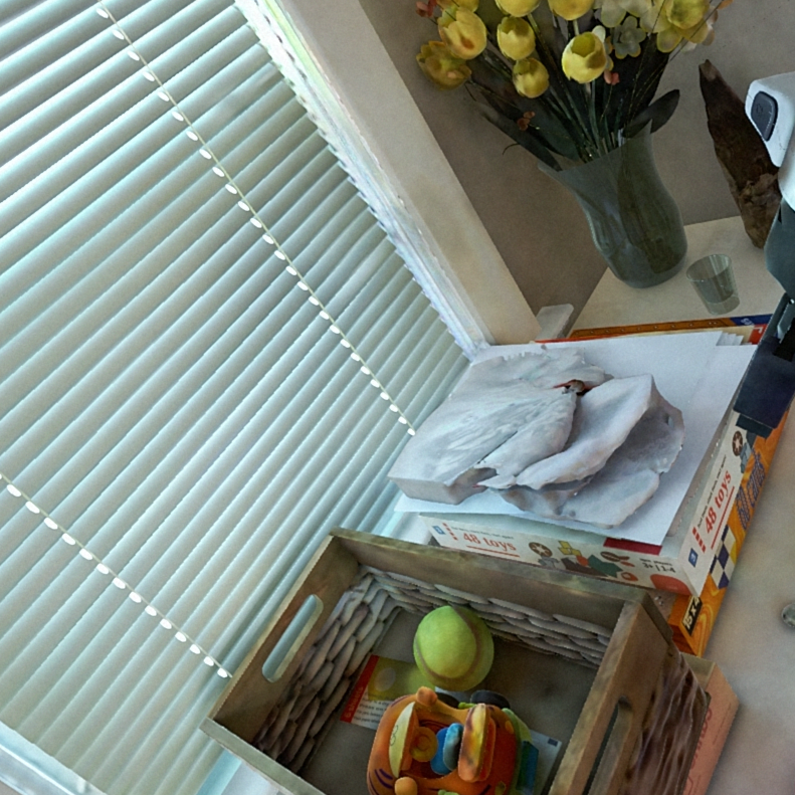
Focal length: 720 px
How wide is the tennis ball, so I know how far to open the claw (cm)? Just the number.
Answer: 6.2
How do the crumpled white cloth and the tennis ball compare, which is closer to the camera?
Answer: tennis ball
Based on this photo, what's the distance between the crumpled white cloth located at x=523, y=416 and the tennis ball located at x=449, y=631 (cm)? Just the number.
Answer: 20.5
